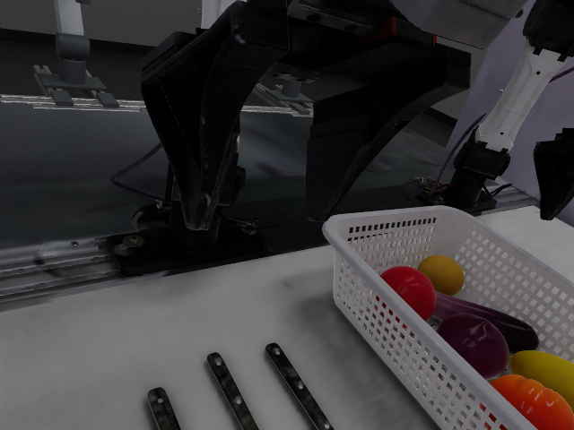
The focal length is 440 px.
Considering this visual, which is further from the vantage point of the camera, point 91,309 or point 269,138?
point 269,138

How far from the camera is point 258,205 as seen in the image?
0.71 metres

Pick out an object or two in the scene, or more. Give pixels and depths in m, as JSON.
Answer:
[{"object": "white plastic basket", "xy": [452, 240], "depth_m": 0.641}]

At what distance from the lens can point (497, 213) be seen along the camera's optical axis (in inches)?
37.75

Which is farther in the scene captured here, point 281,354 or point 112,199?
point 112,199

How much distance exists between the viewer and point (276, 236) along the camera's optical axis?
65.2 centimetres

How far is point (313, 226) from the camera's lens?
0.71 m

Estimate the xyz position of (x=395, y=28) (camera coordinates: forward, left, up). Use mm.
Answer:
(184, -45, 78)

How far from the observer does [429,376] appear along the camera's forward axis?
48.3 cm

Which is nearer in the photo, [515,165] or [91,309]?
[91,309]

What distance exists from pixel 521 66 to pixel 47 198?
758 mm

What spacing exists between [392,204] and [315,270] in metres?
0.30

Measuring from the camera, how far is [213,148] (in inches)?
7.68

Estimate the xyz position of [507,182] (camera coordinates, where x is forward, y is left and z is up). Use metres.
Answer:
(1.147, -0.575, 0.085)

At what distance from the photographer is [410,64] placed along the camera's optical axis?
21.7 centimetres

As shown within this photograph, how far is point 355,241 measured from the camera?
707mm

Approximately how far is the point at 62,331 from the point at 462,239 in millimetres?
518

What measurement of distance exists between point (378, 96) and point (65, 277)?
401mm
